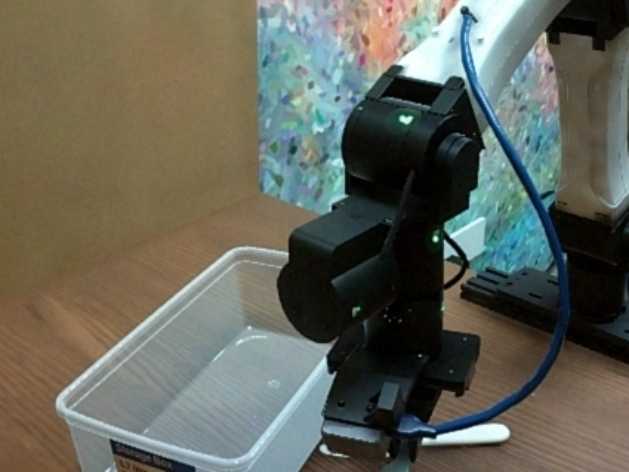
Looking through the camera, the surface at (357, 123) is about 53.1 cm away.
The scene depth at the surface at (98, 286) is 101.7 cm.
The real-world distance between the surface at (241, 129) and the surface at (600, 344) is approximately 59.5 cm.
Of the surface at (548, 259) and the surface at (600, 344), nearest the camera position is the surface at (600, 344).
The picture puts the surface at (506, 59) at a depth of 55.7 cm.
